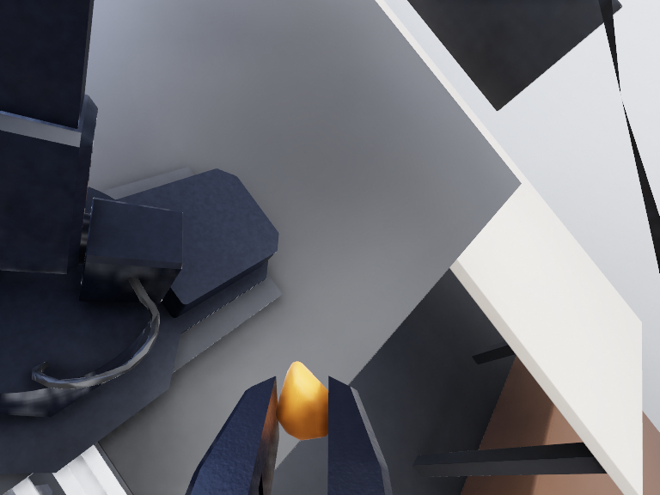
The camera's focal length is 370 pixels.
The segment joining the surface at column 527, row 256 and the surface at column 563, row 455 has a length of 0.527 m.
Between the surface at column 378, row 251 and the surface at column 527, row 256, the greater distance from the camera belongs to the surface at column 527, row 256.
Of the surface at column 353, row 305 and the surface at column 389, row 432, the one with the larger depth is the surface at column 389, row 432.
